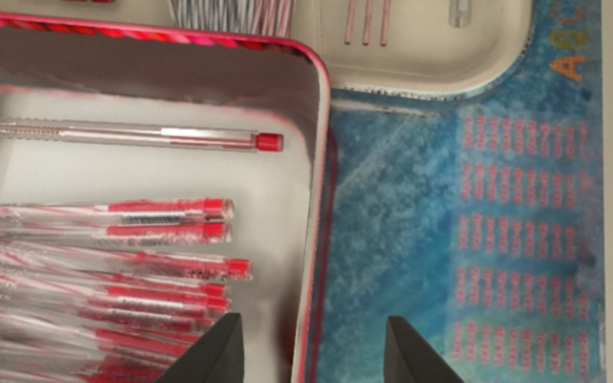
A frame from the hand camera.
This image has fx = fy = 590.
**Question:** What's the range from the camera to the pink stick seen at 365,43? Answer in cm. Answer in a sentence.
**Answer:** The estimated depth of the pink stick seen at 365,43 from the camera is 26.2 cm.

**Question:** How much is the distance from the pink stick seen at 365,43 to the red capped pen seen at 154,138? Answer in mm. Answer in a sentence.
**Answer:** Taking depth into account, the pink stick seen at 365,43 and the red capped pen seen at 154,138 are 102 mm apart.

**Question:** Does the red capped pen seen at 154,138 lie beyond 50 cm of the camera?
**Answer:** No.

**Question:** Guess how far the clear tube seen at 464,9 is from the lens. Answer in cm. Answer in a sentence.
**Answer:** Relative to the camera, the clear tube seen at 464,9 sits at a depth of 25.5 cm.

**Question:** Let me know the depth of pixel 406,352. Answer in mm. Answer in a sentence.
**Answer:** In this image, the depth of pixel 406,352 is roughly 91 mm.

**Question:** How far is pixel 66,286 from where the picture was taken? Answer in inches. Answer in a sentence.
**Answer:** Along the camera's viewing axis, pixel 66,286 is 8.8 in out.

